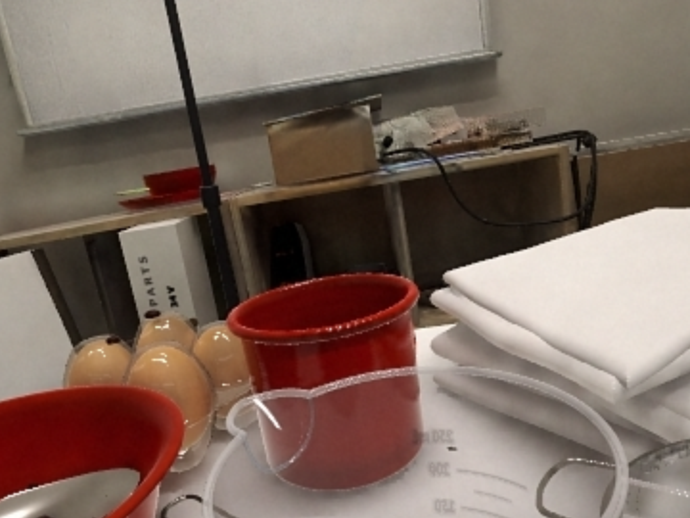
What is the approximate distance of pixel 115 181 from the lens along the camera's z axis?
147.5cm

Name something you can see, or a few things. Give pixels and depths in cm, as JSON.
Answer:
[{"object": "serving spoon", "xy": [77, 511], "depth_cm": 22.6}, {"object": "folded white cloths", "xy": [683, 284], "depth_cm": 24.0}]

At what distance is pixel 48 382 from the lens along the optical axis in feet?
3.645

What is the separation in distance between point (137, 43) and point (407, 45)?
66.8cm

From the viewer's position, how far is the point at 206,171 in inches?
36.80

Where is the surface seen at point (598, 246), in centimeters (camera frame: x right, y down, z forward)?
(14.1, -0.6, 31.5)

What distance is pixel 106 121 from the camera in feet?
4.603

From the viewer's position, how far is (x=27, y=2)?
1.379 metres

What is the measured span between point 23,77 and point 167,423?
1.492 m

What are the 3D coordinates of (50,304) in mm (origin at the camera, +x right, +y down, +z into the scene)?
(-613, 95, 1154)

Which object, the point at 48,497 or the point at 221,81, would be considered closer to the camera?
the point at 48,497

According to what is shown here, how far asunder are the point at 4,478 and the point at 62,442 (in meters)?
0.029

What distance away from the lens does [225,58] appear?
1409 mm

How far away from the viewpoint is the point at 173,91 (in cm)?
142.3

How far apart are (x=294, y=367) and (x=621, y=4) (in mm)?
1517

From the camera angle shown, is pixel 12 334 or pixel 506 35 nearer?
pixel 12 334

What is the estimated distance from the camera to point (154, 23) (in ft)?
4.566
